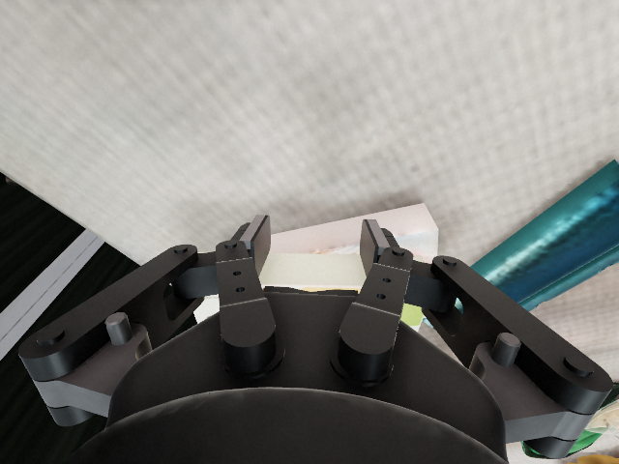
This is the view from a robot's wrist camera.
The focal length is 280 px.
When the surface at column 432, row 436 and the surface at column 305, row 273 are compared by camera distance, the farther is the surface at column 305, row 273.
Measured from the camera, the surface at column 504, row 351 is 7.1 centimetres away.
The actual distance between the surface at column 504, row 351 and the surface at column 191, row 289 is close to 10.5 centimetres.
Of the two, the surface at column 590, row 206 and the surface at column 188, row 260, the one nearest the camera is the surface at column 188, row 260.
